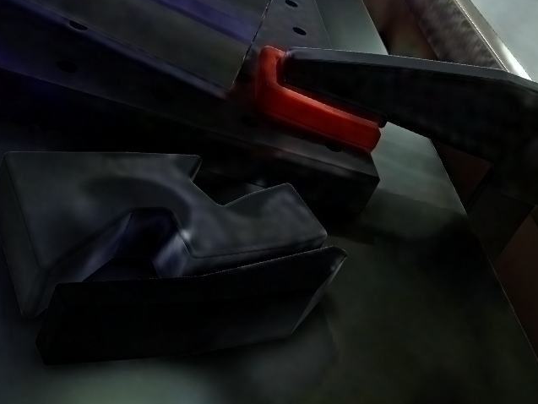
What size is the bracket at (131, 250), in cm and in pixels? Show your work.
Physical size ≈ 6.9 cm
Edges: (6, 260), (326, 236)
Size in the image = √((326 - 6)² + (260 - 236)²) = 321 px
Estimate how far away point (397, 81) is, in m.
0.224
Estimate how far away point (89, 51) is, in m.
0.207
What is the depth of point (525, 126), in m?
0.232
